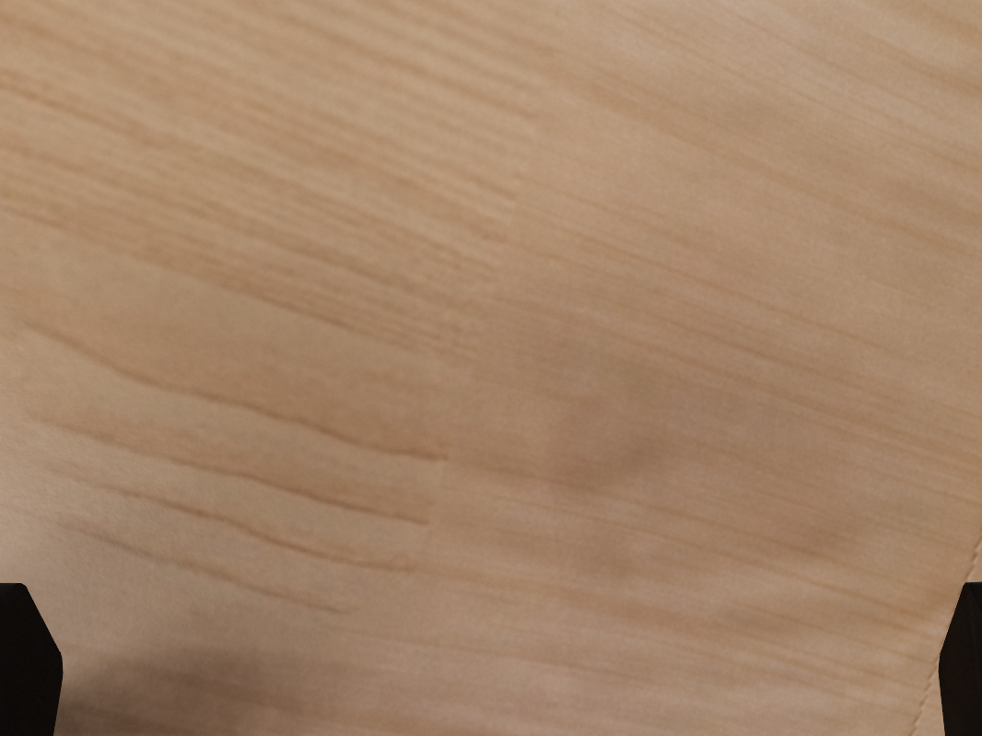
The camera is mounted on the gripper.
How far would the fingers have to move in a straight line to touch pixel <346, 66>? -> 5.2 inches
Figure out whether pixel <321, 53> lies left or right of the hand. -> left
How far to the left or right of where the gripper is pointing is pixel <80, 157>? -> left 2.9 inches
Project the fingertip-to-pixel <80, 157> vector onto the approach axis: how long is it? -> 4.1 inches
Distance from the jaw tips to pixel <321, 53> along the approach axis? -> 5.0 inches
